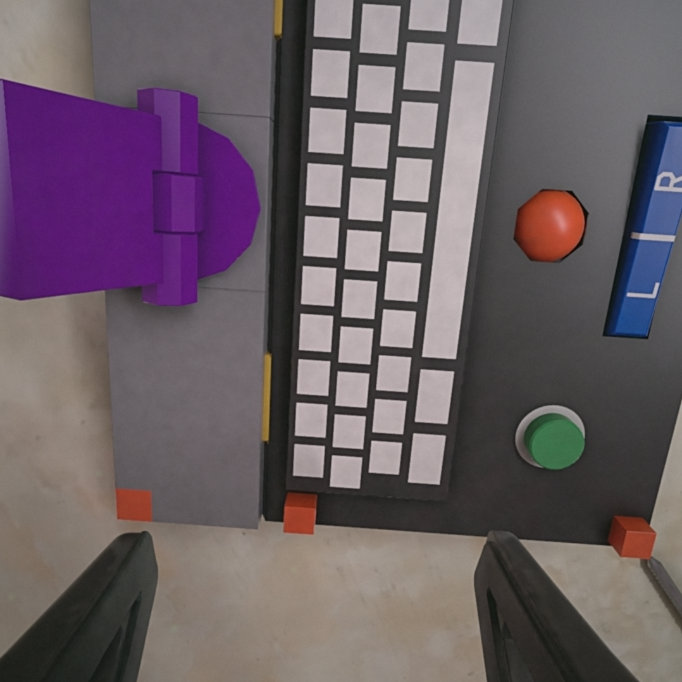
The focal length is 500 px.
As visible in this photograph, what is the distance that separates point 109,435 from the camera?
209 millimetres

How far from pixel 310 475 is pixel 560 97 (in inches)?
5.19

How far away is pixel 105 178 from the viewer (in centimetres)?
10.7

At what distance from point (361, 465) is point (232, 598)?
0.12 m

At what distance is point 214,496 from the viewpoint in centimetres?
16.4

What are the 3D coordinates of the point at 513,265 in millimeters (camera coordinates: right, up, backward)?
(51, 22, -146)

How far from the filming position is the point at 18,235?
94mm

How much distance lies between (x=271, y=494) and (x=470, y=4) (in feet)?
0.51

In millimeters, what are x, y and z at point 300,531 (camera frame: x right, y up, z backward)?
(-13, -62, -163)

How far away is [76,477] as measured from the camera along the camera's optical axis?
21.4 cm

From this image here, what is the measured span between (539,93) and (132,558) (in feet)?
0.48

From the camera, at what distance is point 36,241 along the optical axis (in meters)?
0.10

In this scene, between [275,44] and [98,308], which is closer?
[275,44]

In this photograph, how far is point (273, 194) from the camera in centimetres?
14.4

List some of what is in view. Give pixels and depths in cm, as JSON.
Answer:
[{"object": "hinge", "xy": [184, 197], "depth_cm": 12.3}, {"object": "trackball", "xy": [551, 233], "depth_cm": 13.8}]

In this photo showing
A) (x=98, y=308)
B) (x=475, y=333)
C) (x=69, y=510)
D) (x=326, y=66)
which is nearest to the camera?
(x=326, y=66)

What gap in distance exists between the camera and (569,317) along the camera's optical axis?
0.493ft

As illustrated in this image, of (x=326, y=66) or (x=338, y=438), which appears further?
(x=338, y=438)
